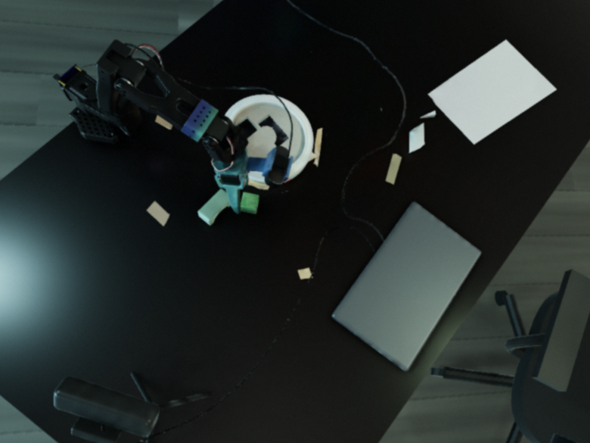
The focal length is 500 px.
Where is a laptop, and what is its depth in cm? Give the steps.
Location: (413, 260)
Endpoints: (368, 344), (451, 228)
Size in the image = sqrt((451 - 368)^2 + (344 - 228)^2) = 143 px
Physical size ≈ 28.9 cm
Depth = focal length * physical size / size in the image = 500 * 28.9 / 143 = 101.0 cm
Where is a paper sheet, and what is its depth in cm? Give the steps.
Location: (479, 100)
Endpoints: (472, 62), (511, 119)
Size in the image = sqrt((511 - 472)^2 + (119 - 62)^2) = 69 px
Physical size ≈ 15.8 cm
Depth = focal length * physical size / size in the image = 500 * 15.8 / 69 = 114.5 cm
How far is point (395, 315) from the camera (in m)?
0.935
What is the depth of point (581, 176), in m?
2.039
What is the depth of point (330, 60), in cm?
105.6
